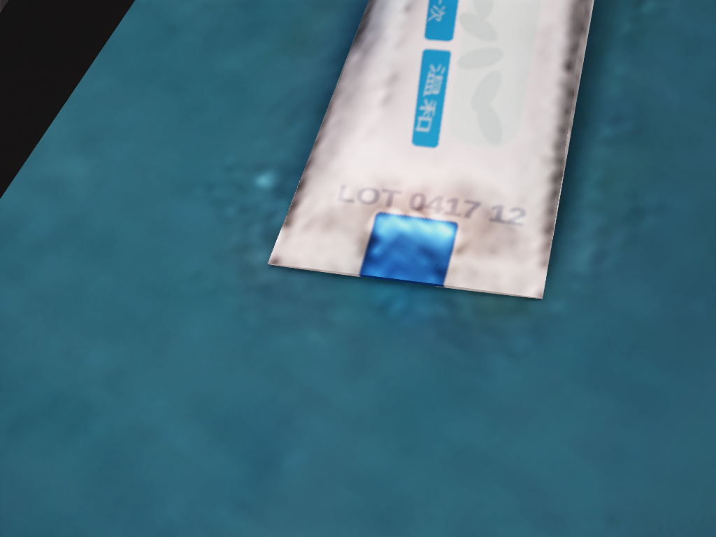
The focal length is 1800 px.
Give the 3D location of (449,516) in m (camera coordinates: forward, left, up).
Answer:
(0.335, -0.017, -0.046)

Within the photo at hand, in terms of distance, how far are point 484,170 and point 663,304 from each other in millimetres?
47

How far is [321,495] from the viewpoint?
342mm

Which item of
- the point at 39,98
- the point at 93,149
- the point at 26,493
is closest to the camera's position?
the point at 39,98

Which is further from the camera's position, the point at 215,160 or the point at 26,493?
the point at 215,160

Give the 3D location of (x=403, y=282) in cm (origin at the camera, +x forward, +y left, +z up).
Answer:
(36.7, -0.9, -0.3)

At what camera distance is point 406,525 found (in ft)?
1.100

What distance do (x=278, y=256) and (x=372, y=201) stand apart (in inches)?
0.89

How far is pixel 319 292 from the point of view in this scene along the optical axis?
36.9 centimetres

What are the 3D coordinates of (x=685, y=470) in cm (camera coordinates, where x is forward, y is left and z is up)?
(33.1, -6.0, -3.7)

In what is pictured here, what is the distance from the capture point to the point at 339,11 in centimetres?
41.3

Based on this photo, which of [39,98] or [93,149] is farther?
[93,149]

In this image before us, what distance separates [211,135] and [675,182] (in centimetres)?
10.3

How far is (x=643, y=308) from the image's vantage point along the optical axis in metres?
0.353

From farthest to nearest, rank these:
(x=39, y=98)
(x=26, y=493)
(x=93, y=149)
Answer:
(x=93, y=149) → (x=26, y=493) → (x=39, y=98)

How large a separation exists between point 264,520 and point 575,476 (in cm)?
5.9

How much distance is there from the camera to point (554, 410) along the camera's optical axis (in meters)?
0.343

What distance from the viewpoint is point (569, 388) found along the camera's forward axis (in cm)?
34.5

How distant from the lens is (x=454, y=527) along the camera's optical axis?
33.3 cm

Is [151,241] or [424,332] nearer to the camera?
[424,332]

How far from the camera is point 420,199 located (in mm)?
372

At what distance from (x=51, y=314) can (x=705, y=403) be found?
137 millimetres

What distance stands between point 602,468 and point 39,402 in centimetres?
11.5
